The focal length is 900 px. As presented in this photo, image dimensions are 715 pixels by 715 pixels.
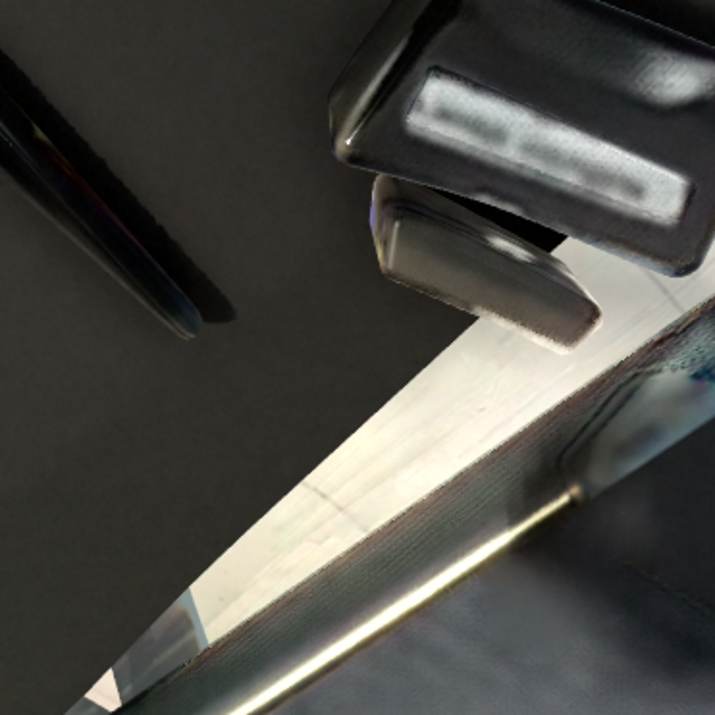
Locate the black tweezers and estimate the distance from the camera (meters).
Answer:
(45,191), 0.146 meters

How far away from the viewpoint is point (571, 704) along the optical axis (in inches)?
7.21

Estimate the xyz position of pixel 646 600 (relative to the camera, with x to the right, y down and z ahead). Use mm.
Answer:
(53, 45, 172)

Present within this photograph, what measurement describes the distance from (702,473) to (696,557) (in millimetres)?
19

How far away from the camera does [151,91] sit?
0.481ft

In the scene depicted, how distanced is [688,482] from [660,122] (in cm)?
6.8

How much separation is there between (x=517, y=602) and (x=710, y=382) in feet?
0.173

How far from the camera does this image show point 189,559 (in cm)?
19.3

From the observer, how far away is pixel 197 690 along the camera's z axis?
19.4 centimetres

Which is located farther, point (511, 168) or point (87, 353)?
point (87, 353)

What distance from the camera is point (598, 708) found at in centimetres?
18.4

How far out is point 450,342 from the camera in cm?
17.2

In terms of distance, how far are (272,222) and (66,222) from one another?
0.116 feet

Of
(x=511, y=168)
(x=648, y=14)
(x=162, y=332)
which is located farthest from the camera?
(x=162, y=332)

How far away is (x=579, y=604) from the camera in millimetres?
171

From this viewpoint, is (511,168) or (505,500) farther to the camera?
(505,500)

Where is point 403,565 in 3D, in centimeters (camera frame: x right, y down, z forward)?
(0.9, 4.0, 17.7)

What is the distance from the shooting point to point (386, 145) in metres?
0.120
